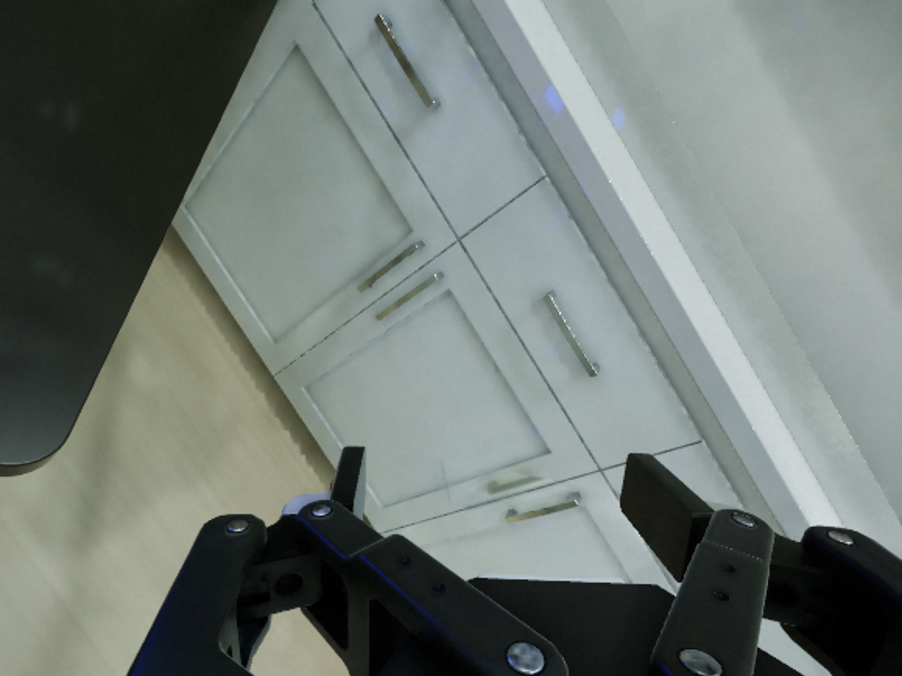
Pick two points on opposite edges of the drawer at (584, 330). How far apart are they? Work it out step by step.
Actual span ≈ 16.6 cm
Edges: (534, 361), (624, 307)
Span in pixels = √((624 − 534)² + (361 − 307)²) = 105 px
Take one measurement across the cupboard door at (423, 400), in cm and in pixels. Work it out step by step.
Actual span ≈ 47.0 cm
Edges: (367, 308), (486, 501)
Span in pixels = √((486 − 367)² + (501 − 308)²) = 227 px
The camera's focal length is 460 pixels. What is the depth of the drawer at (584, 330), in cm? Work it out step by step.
Depth = focal length × actual span ÷ span in pixels = 460 × 16.6 ÷ 105 = 72.7 cm
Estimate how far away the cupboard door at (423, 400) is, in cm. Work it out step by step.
Depth = focal length × actual span ÷ span in pixels = 460 × 47.0 ÷ 227 = 95.2 cm
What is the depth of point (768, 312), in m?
1.12
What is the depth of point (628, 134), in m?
1.12
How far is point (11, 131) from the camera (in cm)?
25.8
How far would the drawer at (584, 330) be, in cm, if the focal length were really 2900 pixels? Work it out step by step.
Depth = focal length × actual span ÷ span in pixels = 2900 × 16.6 ÷ 105 = 458.5 cm
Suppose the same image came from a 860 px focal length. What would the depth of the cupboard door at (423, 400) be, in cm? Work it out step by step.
Depth = focal length × actual span ÷ span in pixels = 860 × 47.0 ÷ 227 = 178.1 cm
